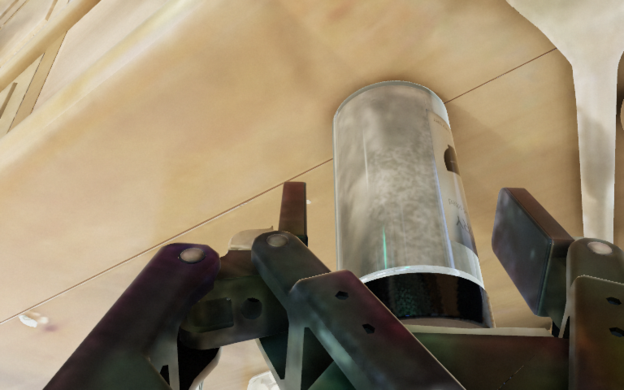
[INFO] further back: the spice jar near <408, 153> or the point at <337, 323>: the spice jar near <408, 153>
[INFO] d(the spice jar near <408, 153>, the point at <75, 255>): 199mm
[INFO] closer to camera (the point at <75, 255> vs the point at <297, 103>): the point at <297, 103>
